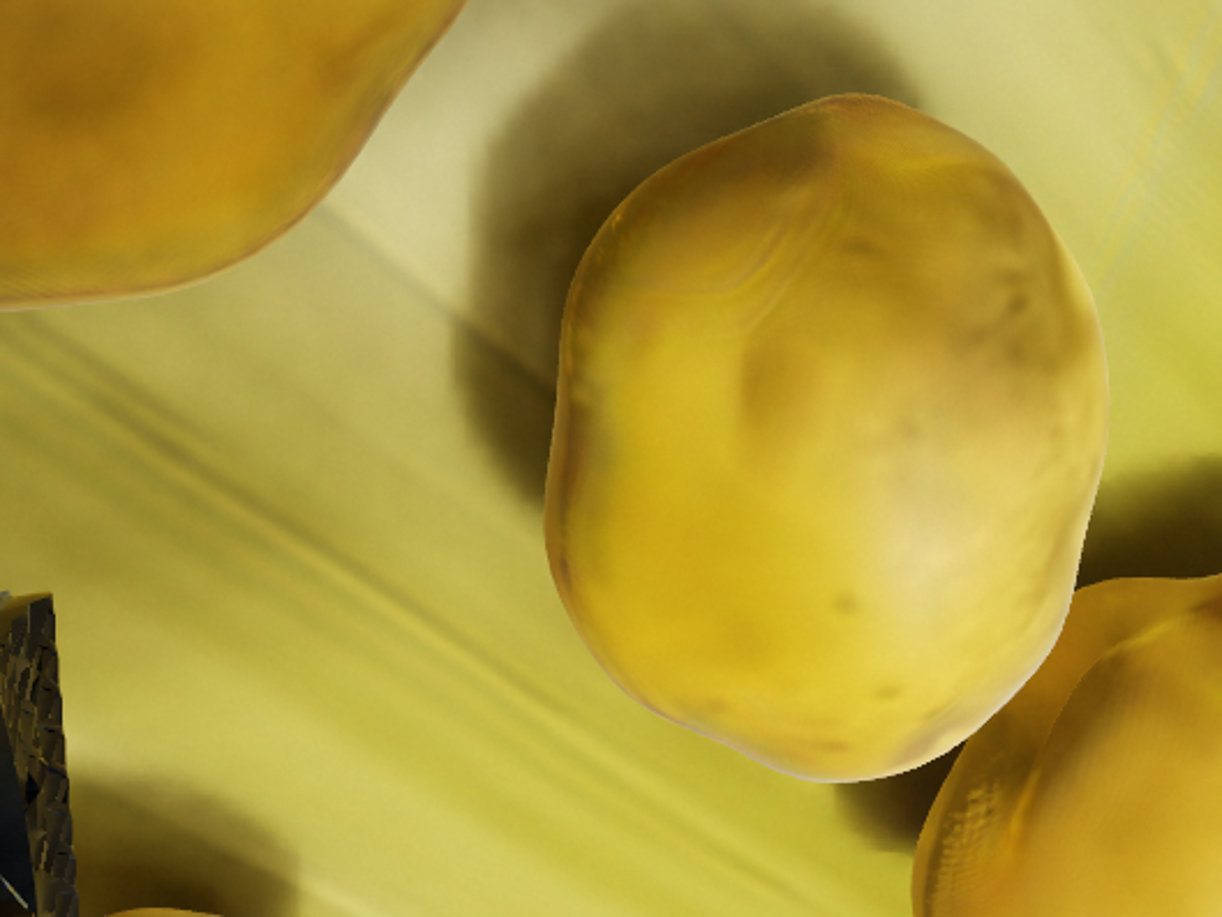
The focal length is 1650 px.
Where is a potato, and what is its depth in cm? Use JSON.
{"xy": [839, 465], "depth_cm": 17.0}
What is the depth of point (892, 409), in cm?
16.8
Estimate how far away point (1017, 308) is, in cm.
17.1
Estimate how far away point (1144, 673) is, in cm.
23.9
